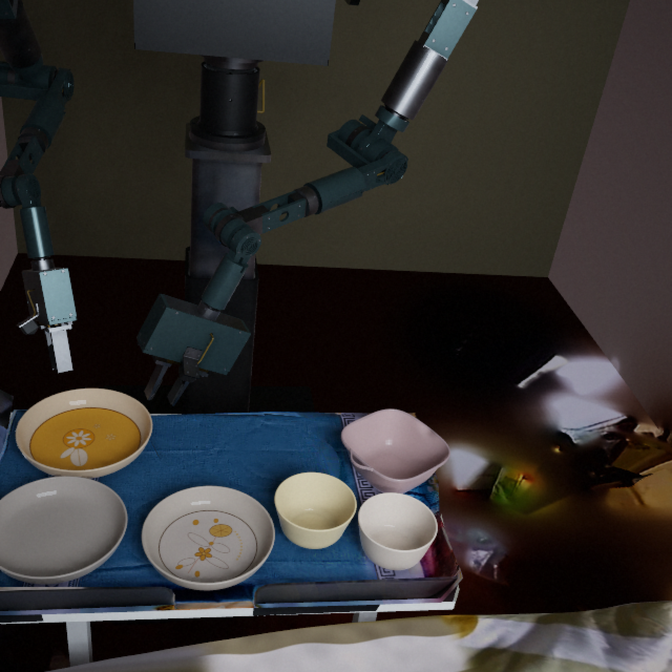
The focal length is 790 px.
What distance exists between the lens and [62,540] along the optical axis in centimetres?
108.1

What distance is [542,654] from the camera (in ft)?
3.995

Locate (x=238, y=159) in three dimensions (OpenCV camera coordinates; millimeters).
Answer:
(-169, -308, 1372)

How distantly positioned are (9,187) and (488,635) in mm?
1024

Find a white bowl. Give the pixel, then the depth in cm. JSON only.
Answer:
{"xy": [412, 532], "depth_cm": 116.4}

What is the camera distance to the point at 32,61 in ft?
4.565

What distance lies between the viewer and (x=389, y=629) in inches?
47.84

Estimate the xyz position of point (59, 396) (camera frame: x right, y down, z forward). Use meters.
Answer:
(-0.456, 0.100, 1.299)

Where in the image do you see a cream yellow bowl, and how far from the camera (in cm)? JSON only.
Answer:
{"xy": [296, 500], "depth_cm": 117.0}

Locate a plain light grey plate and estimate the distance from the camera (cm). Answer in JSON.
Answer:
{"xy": [91, 523], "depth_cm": 111.3}

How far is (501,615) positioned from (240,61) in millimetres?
1005

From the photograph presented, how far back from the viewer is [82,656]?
1.257 meters

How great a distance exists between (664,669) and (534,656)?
8.78 inches

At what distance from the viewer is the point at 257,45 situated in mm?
1270

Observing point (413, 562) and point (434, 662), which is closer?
point (413, 562)

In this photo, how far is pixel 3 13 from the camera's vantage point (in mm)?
1278

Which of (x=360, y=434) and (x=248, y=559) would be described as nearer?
(x=248, y=559)

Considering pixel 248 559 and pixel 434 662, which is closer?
pixel 248 559

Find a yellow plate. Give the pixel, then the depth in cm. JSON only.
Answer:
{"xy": [95, 442], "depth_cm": 125.5}

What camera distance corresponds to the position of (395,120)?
4.413 feet

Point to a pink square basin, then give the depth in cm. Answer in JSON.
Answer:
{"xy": [395, 435], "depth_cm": 133.3}

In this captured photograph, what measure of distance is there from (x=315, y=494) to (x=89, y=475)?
1.099ft
